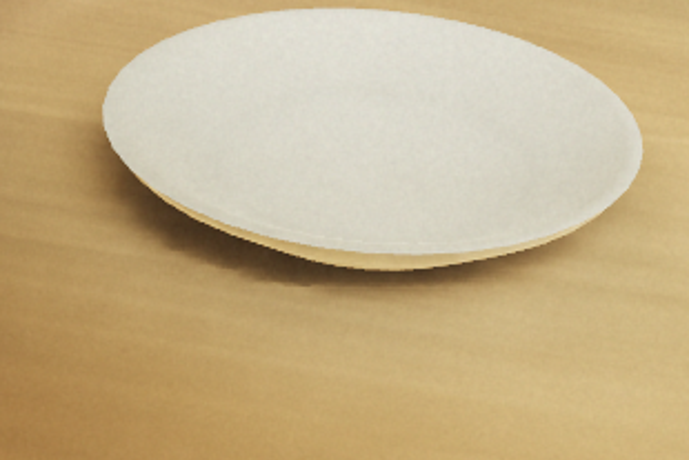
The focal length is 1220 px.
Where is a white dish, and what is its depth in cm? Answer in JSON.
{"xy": [361, 154], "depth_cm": 22.4}
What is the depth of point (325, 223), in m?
0.202
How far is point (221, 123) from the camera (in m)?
0.225
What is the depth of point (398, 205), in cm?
21.0
